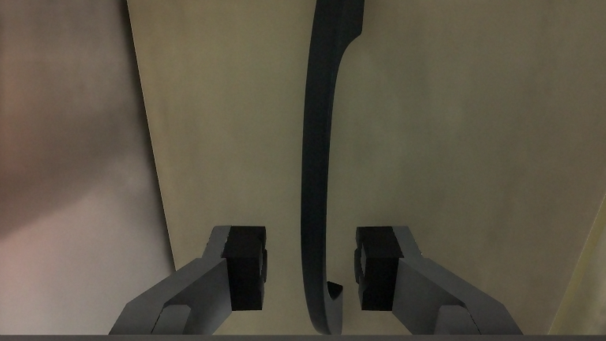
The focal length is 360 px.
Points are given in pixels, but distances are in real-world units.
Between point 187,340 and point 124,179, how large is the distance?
0.344 feet

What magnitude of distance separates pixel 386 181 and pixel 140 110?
101mm

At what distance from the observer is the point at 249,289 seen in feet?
0.312

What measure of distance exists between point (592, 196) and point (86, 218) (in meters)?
0.157

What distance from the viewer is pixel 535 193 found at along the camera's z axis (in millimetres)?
93

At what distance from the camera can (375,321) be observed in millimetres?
135

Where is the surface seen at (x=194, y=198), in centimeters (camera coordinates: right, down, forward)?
(-4.5, 1.2, 15.0)

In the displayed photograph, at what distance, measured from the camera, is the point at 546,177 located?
90 mm

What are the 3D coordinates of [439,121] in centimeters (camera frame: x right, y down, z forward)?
(3.7, -1.3, 9.8)

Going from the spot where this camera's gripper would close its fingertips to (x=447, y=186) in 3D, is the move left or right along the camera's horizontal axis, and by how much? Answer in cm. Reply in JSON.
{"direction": "right", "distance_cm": 3.9}

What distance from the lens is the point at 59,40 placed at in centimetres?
11.4

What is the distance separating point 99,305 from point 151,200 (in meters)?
0.046

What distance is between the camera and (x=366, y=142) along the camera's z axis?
0.357 ft

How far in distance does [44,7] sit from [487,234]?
146 mm

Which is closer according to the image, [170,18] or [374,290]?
[374,290]

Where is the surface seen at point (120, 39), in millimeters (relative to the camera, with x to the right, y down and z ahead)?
(-67, -48, 133)

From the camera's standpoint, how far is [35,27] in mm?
107

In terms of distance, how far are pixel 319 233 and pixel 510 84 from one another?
2.33 inches

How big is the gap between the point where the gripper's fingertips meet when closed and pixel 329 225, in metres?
0.017

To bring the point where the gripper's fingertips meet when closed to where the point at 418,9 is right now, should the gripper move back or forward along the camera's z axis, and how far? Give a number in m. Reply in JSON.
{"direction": "back", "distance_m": 0.022}

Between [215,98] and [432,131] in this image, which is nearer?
[432,131]

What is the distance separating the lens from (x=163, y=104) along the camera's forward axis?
0.136 metres

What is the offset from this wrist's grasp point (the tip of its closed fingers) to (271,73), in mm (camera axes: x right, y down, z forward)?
(-12, -52, 2)

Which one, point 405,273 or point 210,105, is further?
point 210,105

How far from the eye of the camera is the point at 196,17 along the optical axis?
118 millimetres
